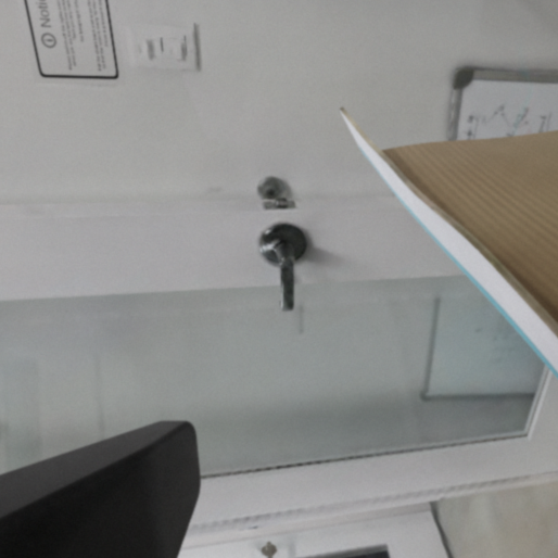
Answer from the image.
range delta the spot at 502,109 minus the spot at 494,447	-0.33 m
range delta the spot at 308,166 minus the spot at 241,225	0.20 m
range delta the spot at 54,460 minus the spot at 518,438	-1.68 m
